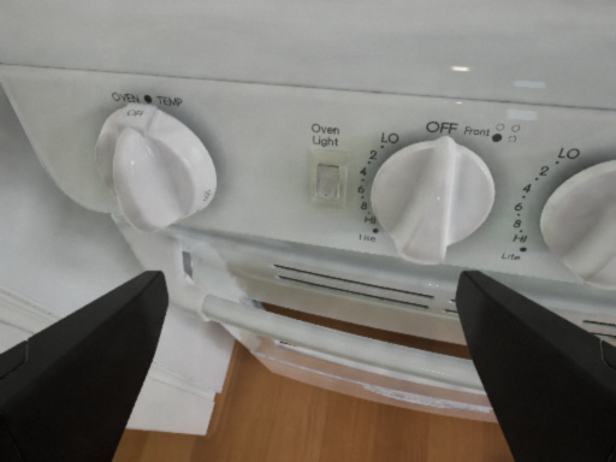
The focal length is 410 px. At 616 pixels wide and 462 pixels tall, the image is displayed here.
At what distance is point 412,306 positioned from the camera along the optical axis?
28.4cm

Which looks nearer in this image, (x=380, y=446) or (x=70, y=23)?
(x=70, y=23)

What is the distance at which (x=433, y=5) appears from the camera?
147mm

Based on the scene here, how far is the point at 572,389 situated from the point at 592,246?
121mm

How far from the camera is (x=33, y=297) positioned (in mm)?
363

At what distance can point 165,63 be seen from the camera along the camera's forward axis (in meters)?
0.175

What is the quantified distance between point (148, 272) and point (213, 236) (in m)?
0.175

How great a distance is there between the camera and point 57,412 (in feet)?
0.215

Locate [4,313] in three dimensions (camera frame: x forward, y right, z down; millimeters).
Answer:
(337, -252, 68)

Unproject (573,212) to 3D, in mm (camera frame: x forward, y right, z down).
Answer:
(161, 105, -7)

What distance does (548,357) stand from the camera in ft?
0.231

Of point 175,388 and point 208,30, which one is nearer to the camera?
point 208,30

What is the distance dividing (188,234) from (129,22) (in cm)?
14.0

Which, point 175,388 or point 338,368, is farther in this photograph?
point 175,388

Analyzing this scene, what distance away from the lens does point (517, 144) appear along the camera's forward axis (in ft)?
0.540

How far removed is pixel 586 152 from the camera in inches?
6.32
